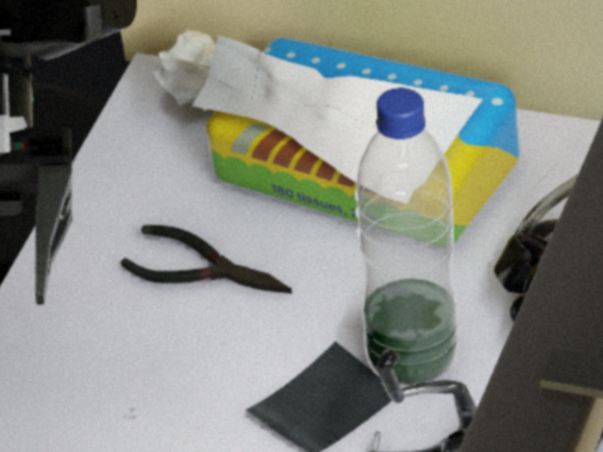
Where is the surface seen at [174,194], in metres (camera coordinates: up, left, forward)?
(0.022, 0.090, 2.488)

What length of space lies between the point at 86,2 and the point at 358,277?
387 mm

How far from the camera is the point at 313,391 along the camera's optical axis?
2.330 meters

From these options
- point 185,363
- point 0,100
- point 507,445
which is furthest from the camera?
point 185,363

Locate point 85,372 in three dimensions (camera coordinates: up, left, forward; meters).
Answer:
(-0.098, 0.145, 2.368)

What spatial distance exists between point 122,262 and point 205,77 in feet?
0.574

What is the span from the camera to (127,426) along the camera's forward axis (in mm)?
2326

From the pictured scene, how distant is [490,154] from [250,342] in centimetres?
21.2

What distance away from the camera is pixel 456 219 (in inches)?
94.44

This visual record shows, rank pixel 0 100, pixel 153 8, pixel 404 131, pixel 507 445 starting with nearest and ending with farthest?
1. pixel 507 445
2. pixel 0 100
3. pixel 404 131
4. pixel 153 8

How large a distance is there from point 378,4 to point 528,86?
4.81 inches

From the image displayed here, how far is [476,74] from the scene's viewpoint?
251.6 cm

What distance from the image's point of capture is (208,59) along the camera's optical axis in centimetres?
249.0

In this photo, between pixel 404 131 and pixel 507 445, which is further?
pixel 404 131

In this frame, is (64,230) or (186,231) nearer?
(64,230)

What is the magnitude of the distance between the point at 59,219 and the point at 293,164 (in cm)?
33.1

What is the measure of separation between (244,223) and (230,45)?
0.411 feet

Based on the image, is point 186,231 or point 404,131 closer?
point 404,131

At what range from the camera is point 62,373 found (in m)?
2.369

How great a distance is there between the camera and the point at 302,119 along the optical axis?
95.04 inches

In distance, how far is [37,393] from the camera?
92.80 inches

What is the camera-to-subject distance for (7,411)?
92.43 inches

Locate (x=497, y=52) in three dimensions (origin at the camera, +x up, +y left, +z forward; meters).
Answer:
(0.123, -0.139, 2.495)
